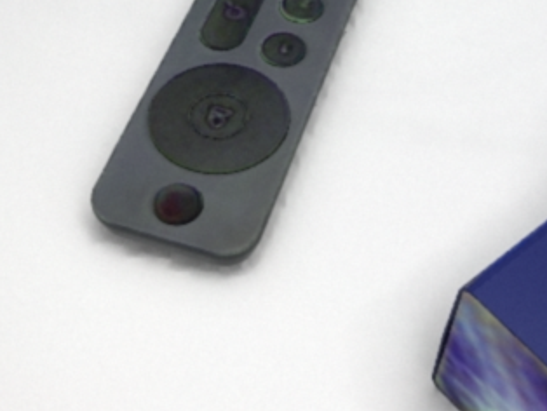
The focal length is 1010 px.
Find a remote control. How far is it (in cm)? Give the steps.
Position in the image: (249, 56)
Edges: (170, 41), (316, 100)
Span in the image = sqrt((316 - 170)^2 + (100 - 41)^2) = 157 px
Physical span: about 4.6 cm
Depth = focal length * physical span / span in the image = 1010 * 4.6 / 157 = 29.6 cm
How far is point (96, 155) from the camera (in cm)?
27.8
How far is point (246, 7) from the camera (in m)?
0.30
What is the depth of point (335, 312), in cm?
25.0
